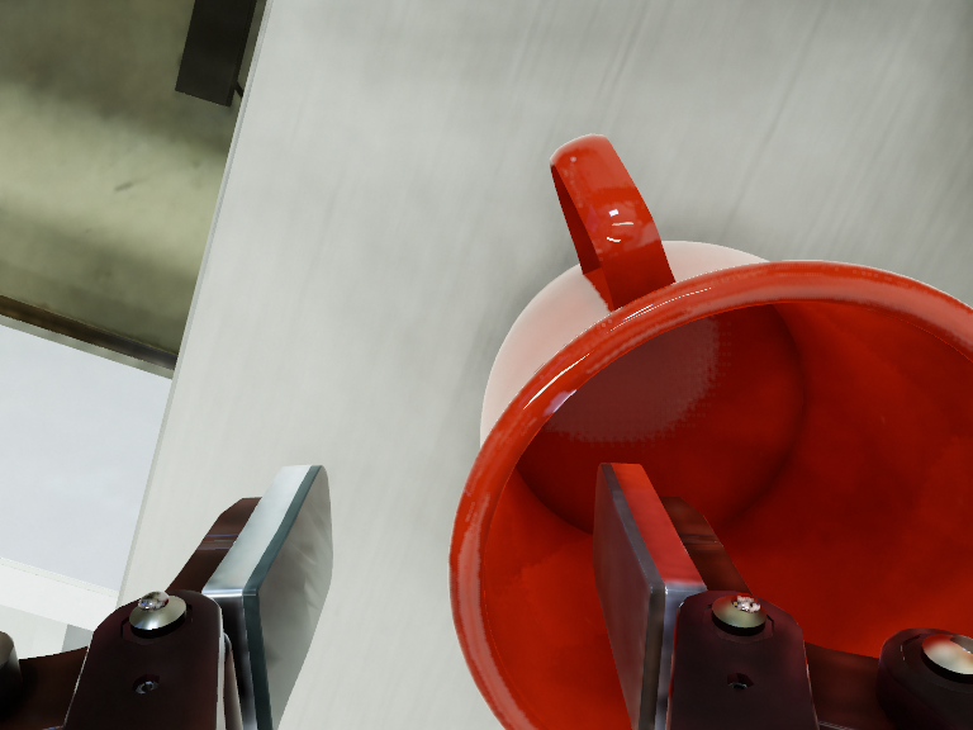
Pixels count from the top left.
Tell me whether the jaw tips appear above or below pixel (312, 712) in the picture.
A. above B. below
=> A
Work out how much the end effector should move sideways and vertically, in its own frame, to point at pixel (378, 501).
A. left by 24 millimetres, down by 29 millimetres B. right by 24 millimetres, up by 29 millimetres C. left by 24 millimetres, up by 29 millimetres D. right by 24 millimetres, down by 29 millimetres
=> A
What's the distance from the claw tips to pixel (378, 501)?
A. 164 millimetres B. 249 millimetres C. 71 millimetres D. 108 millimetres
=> C
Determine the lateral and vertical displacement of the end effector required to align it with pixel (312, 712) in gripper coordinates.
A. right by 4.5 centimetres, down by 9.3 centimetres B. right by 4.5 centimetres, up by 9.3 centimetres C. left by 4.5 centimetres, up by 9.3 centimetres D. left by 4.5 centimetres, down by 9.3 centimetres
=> D
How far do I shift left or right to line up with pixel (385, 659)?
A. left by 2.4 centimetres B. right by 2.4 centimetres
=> A
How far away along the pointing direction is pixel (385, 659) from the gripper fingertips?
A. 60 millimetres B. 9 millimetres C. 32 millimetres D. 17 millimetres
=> A
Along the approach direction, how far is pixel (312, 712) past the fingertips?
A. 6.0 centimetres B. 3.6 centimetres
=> A
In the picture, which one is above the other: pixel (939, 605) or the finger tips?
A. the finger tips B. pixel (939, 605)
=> A
